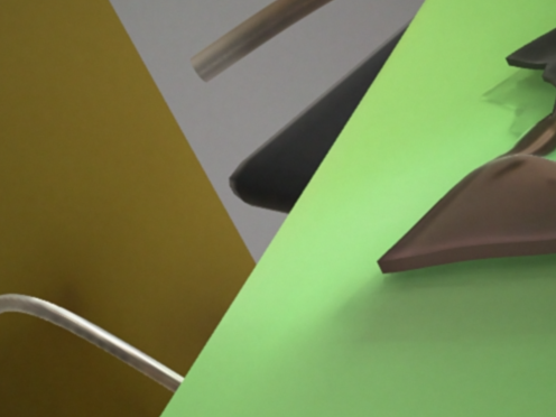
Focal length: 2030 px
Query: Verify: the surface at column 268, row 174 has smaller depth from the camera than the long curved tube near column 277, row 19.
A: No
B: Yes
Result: A
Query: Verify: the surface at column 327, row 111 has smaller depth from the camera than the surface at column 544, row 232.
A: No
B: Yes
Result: A
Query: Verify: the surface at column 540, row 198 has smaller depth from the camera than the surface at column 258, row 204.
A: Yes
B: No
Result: A
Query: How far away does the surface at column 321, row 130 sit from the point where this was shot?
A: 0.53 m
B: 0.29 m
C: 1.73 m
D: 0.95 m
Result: C
